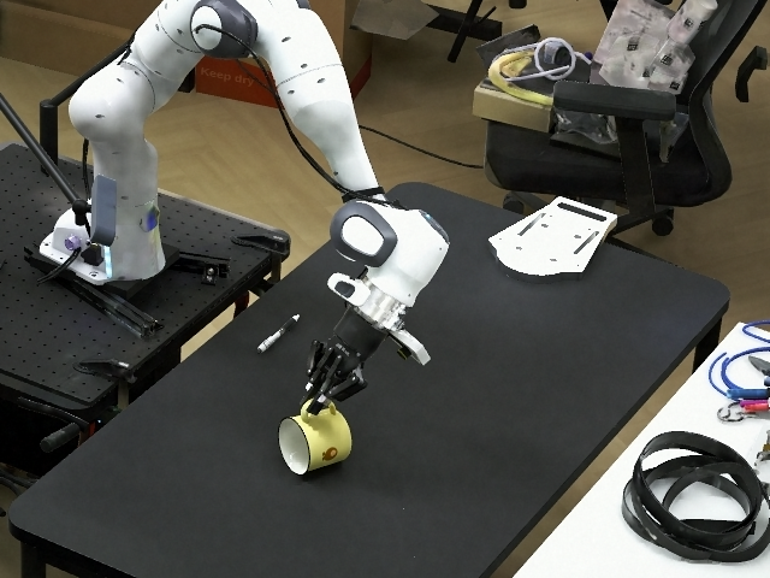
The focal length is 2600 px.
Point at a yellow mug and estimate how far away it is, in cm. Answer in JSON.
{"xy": [304, 447], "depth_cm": 418.3}
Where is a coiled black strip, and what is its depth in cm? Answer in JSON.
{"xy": [696, 536], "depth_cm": 404.8}
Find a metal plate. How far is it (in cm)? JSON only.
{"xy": [539, 251], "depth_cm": 474.1}
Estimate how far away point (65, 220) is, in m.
4.534
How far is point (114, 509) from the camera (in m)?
4.036
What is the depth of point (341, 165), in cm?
416.7
